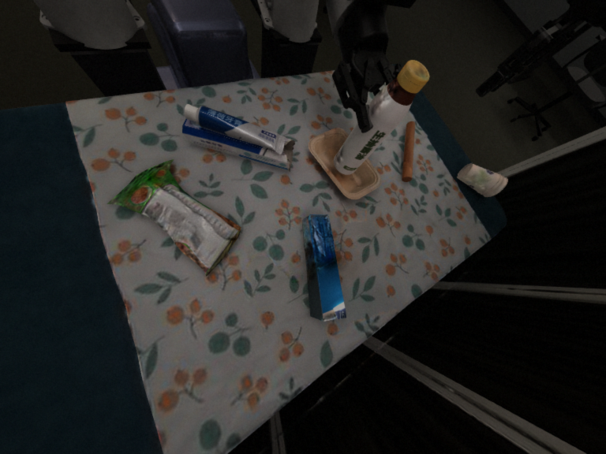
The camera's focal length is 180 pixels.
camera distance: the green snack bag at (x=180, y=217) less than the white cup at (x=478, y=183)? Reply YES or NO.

YES.

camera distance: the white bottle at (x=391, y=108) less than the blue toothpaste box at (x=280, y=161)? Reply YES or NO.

YES.

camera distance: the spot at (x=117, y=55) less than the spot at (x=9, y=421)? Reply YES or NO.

NO.

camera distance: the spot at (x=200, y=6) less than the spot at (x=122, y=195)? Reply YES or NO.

NO.

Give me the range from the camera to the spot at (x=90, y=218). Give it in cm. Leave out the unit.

31.1

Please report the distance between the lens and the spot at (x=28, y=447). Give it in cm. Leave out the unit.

22.9

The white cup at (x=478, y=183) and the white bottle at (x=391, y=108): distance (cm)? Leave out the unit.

49.2

